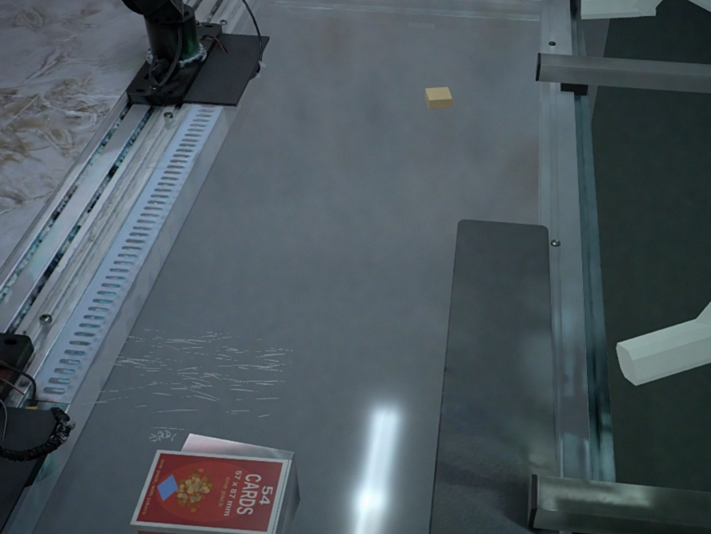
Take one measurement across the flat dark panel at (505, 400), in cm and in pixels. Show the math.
Physical span ~ 9.3 cm
Edges: (441, 395), (554, 404)
Span in the image = sqrt((554 - 441)**2 + (404 - 395)**2) = 113 px
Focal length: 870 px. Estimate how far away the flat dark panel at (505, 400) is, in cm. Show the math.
Depth = focal length * physical span / span in the image = 870 * 9.3 / 113 = 71.6 cm
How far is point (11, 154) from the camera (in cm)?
98.2
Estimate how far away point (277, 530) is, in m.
0.550
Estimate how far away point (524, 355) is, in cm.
75.2
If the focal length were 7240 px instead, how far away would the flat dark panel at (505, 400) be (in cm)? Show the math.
Depth = focal length * physical span / span in the image = 7240 * 9.3 / 113 = 595.9 cm
